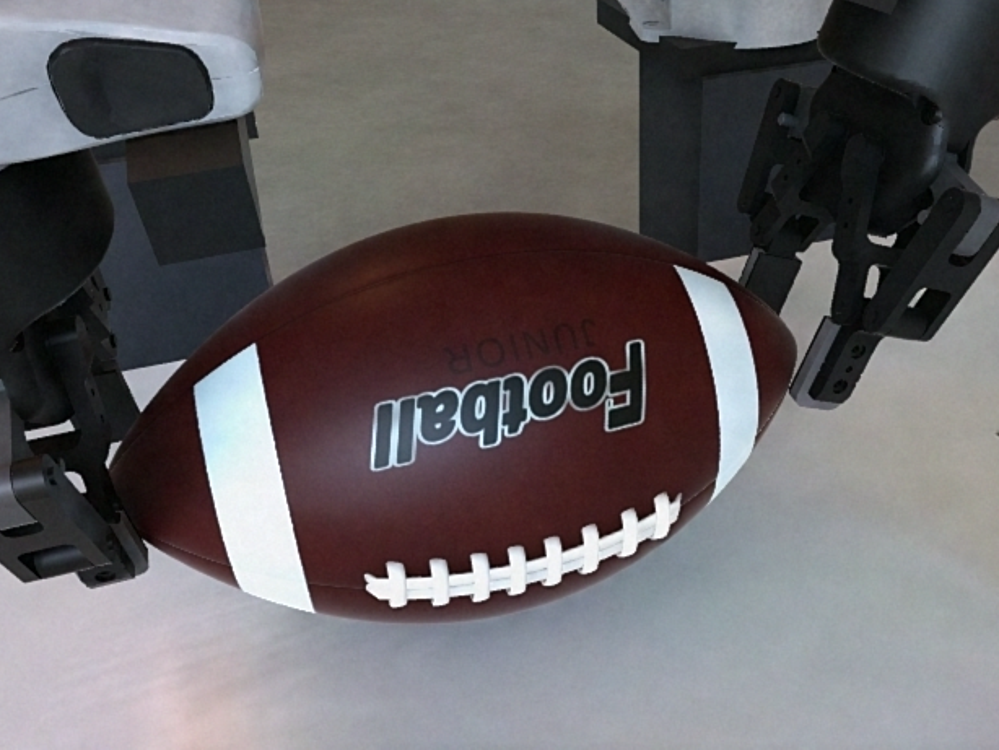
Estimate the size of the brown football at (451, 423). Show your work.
Physical span ≈ 21.5 cm
Edges: (178, 561), (737, 281)
Span in pixels = sqrt((737 - 178)^2 + (561 - 281)^2) = 625 px
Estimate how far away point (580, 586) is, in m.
0.35
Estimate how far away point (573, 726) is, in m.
0.35
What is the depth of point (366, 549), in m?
0.31
